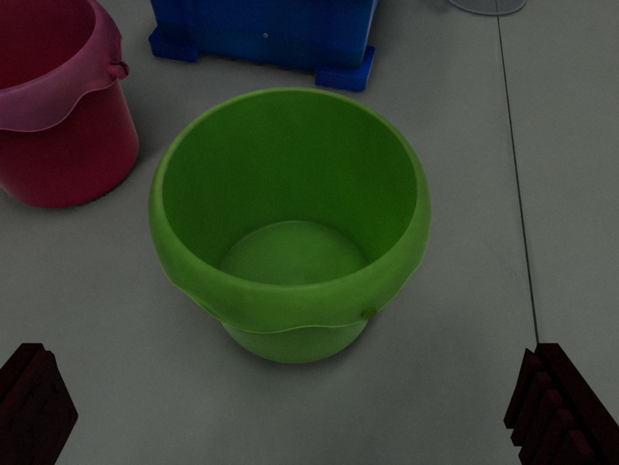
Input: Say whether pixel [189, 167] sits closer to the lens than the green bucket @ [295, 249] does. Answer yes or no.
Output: yes
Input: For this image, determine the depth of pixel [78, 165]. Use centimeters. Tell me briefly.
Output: Seen from the camera, pixel [78, 165] lies at a depth of 26.5 cm.
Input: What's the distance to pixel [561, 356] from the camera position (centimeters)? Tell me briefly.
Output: Seen from the camera, pixel [561, 356] lies at a depth of 8.3 cm.
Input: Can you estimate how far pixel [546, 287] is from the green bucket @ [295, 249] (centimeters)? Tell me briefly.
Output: The distance separating the green bucket @ [295, 249] and pixel [546, 287] is roughly 15.1 cm.
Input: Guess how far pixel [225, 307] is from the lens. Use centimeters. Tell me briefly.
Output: The depth of pixel [225, 307] is 15.6 cm.
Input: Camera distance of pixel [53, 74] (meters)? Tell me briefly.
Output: In this image, the depth of pixel [53, 74] is roughly 0.217 m.
